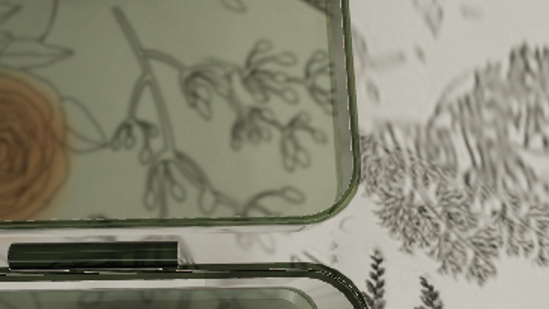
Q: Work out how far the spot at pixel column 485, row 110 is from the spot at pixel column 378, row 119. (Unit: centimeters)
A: 2.6cm or so.
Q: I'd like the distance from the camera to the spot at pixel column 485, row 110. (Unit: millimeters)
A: I'd say 182mm.
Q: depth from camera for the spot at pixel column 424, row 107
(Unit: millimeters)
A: Around 181mm.
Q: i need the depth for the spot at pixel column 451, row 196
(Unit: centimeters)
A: Its depth is about 17.8cm.
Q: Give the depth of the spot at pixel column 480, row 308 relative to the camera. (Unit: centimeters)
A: Estimated at 17.3cm.
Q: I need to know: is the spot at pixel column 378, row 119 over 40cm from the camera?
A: No
